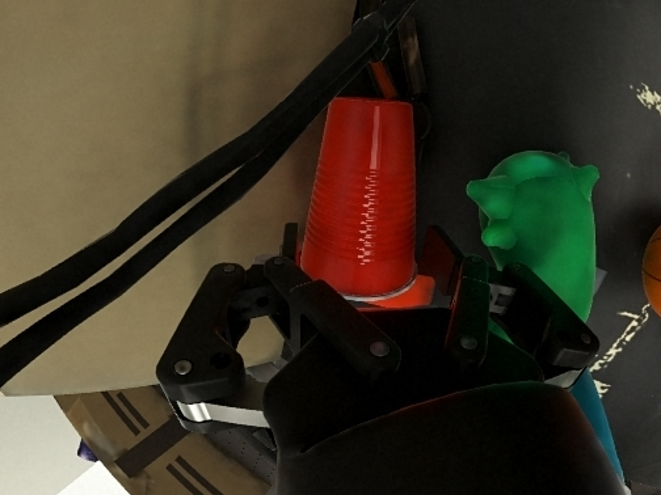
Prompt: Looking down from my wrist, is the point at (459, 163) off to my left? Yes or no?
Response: no

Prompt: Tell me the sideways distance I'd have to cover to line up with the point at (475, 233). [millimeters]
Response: Approximately 79 mm to the right.

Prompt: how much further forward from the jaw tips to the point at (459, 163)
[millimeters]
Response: I'd say 22 mm.

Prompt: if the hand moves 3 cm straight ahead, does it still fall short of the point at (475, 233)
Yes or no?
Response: no

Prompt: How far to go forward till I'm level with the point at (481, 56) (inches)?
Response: Looks like 0.7 in.

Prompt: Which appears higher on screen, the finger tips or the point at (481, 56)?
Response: The point at (481, 56) is higher in the picture.

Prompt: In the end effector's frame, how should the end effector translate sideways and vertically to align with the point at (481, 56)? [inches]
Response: It's 2.8 in to the right and 4.2 in up in the gripper's frame.

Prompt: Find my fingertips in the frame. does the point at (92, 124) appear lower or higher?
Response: The point at (92, 124) is higher in the frame.

